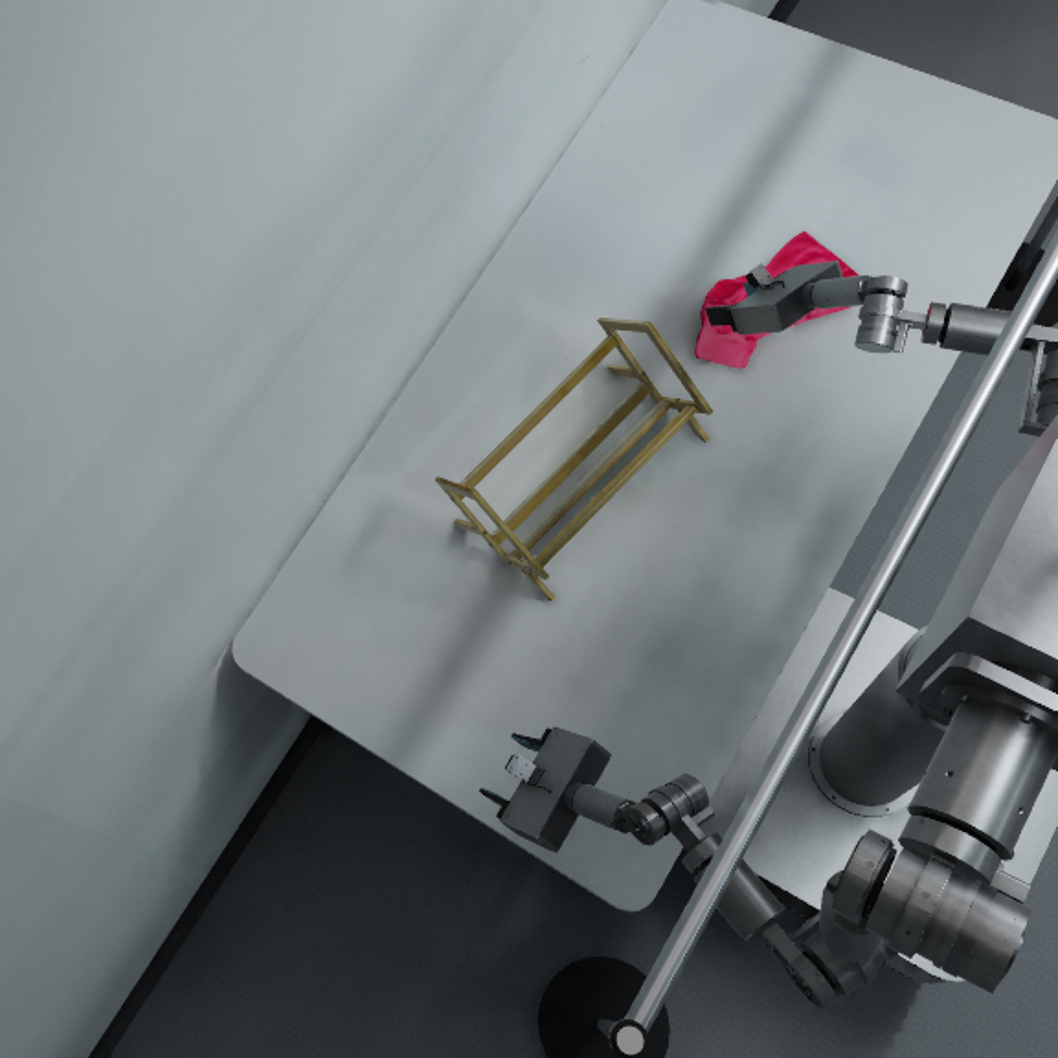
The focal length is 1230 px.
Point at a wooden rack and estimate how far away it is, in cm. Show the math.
Pixel: (634, 465)
Edges: (488, 545), (675, 358)
Size in pixels = √((675 − 488)² + (545 − 358)²) = 264 px
Physical size ≈ 42.7 cm
Depth = focal length × physical size / size in pixels = 1230 × 42.7 / 264 = 198.9 cm
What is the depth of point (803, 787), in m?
2.183
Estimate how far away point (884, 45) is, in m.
3.205
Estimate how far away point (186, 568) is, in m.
1.857
